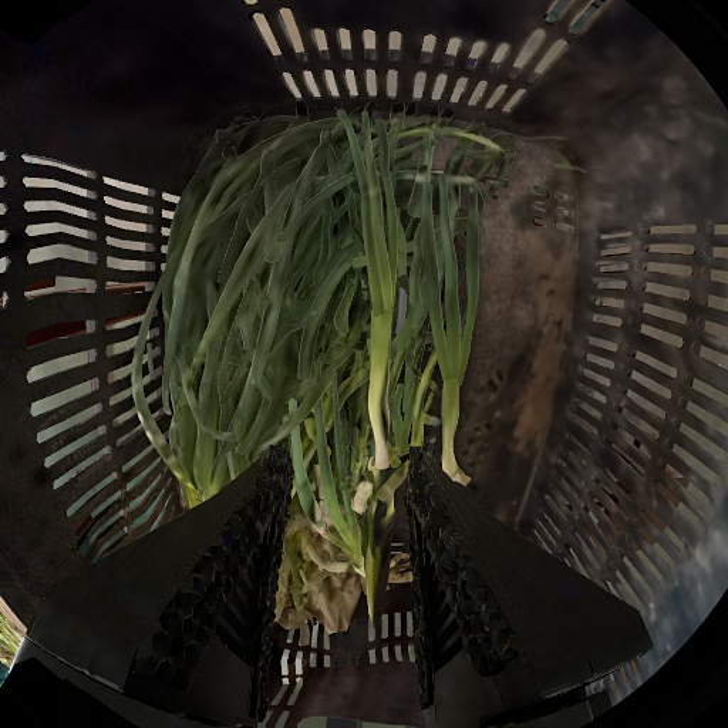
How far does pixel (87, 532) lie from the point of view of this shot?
147 millimetres
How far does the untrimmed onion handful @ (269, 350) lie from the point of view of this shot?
236 millimetres
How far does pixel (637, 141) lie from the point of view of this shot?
161 millimetres
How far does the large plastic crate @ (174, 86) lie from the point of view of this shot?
158 millimetres
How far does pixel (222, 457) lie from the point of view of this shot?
231 millimetres
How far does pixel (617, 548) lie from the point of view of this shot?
190 millimetres
